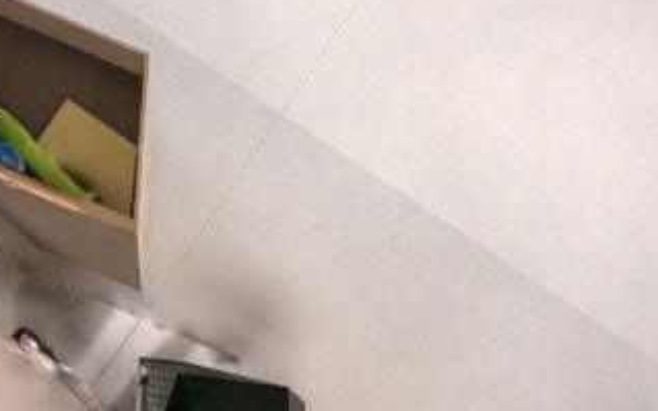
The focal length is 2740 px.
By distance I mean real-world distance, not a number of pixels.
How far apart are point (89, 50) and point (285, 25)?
46.4 centimetres

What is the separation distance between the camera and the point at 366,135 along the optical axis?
4765mm

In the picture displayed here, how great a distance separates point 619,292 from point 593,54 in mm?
430

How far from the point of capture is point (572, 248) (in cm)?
472.8

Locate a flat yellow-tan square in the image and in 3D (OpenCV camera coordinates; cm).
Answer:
(110,174), at (-35.2, -5.0, 441.9)

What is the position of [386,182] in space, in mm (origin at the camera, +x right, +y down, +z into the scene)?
(100, -39, 4744)

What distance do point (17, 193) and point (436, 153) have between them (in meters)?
0.788

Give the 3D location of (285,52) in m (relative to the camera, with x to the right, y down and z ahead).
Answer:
(-0.076, -0.267, 4.797)

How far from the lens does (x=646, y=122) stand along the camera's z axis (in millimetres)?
4794

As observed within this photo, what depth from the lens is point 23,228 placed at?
180.81 inches

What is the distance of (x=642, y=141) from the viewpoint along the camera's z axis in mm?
4785

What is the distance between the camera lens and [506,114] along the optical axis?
4786mm

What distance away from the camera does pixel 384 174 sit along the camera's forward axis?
4.747m

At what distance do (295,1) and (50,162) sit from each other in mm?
631

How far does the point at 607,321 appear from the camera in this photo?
15.411ft
